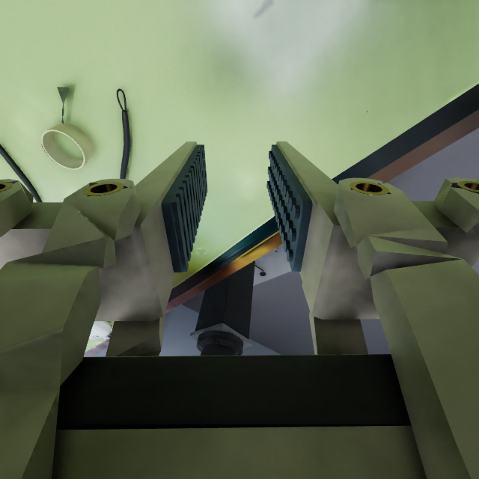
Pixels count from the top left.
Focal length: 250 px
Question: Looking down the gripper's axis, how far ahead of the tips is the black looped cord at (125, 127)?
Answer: 16.5 centimeters

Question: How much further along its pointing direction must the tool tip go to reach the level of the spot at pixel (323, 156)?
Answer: 15.5 centimeters

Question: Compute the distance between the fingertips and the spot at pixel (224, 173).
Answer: 18.2 centimeters

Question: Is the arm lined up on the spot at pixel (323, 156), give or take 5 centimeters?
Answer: no

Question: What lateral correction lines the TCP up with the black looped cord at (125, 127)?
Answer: 11.0 centimeters to the left

